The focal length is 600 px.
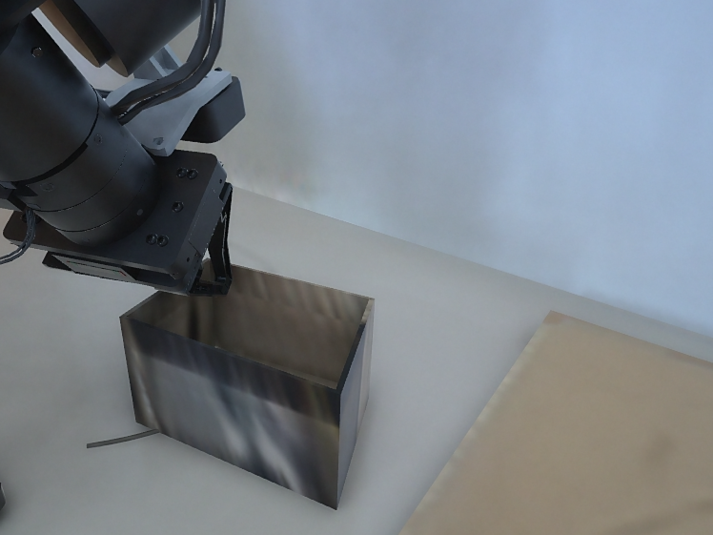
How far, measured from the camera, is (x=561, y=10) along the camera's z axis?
1.528ft

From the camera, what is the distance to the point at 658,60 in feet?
1.438

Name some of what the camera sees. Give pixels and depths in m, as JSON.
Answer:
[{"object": "small open-topped box", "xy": [270, 393], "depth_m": 0.299}]

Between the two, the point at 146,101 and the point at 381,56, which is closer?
the point at 146,101

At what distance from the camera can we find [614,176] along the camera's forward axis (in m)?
0.484

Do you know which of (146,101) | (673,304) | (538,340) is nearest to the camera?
(146,101)

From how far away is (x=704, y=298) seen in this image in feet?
1.555

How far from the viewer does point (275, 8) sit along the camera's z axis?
631 millimetres

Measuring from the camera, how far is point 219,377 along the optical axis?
0.312 meters

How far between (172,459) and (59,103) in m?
0.205

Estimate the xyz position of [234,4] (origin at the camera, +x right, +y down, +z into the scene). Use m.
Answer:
(-0.136, -0.293, 0.664)

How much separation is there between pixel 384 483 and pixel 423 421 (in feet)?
0.192

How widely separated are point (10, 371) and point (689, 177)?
1.663ft

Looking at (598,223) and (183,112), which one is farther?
(598,223)

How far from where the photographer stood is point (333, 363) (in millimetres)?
393

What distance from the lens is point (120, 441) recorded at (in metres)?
0.348

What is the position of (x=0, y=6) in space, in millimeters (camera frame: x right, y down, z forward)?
(-123, -90, 205)

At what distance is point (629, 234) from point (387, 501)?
310 millimetres
